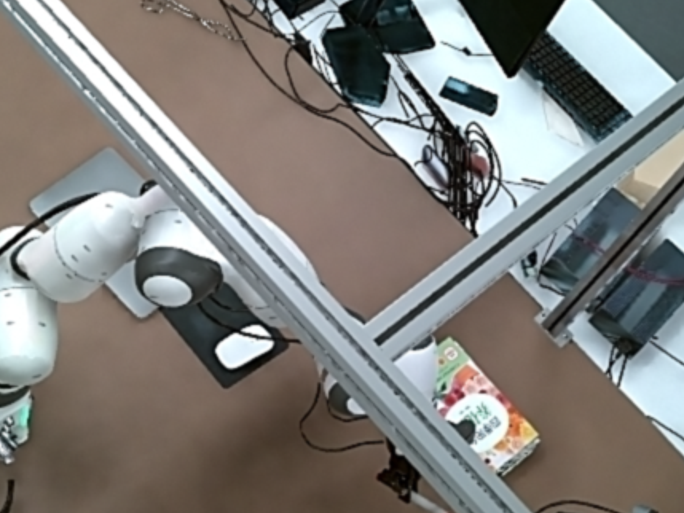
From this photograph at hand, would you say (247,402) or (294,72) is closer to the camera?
(247,402)

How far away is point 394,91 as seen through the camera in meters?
3.488

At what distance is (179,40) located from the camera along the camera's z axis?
3363 millimetres

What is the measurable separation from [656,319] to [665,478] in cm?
31.7

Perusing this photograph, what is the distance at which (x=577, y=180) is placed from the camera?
189.9 cm

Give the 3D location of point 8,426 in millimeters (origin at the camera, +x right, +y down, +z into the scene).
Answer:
(-543, 277, 2754)

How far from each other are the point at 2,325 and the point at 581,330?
1285 millimetres

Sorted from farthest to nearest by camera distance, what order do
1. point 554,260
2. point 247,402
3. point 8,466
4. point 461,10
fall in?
1. point 461,10
2. point 554,260
3. point 247,402
4. point 8,466

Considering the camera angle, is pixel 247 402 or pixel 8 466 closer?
pixel 8 466

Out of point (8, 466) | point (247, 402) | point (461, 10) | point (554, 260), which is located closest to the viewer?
point (8, 466)

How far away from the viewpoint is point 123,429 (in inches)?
114.11

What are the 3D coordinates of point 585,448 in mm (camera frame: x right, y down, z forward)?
(454, 357, 3184)

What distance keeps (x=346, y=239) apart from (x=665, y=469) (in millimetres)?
738

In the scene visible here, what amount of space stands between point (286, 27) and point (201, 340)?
2.557 ft

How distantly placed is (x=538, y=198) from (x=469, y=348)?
1.381 m

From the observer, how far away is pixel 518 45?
3364 millimetres

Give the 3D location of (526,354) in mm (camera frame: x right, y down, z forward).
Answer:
(352, 186, 3249)

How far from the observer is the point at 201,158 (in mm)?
1736

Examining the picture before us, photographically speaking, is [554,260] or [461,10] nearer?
[554,260]

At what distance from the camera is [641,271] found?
337.8 cm

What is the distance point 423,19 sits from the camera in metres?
3.616

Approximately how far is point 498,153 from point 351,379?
1.857m

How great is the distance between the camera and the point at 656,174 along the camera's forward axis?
11.371ft
